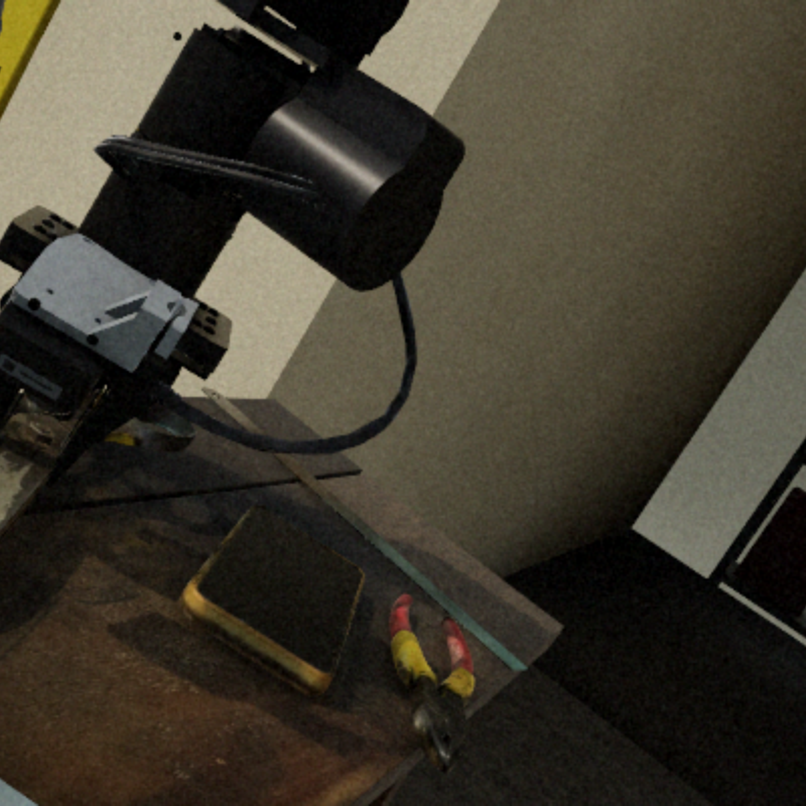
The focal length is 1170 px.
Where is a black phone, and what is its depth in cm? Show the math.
Location: (291, 597)
Endpoints: (212, 554), (346, 640)
Size in the image = √((346 − 212)² + (640 − 554)²) = 159 px
Real size ≈ 7.7 cm
Depth = focal length × real size ÷ size in the image = 1170 × 7.7 ÷ 159 = 56.7 cm
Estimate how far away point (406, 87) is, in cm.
99.0
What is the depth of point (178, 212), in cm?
47.6
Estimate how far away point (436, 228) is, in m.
1.125
